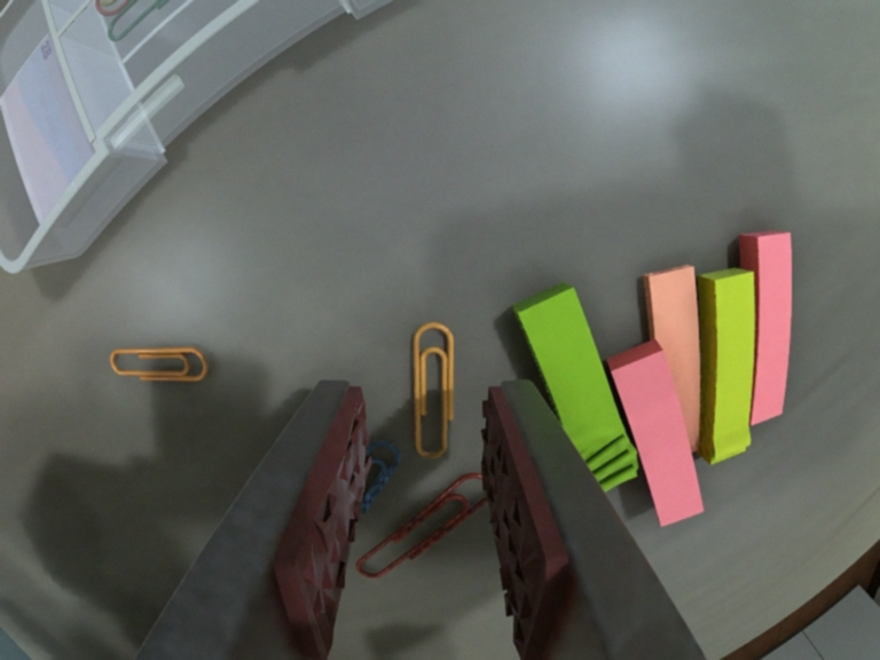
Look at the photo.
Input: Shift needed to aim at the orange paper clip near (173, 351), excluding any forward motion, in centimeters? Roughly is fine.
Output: left: 6, then up: 1
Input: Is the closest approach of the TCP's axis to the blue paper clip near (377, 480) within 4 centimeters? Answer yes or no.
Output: yes
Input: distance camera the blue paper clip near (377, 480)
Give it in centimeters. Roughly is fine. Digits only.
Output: 10
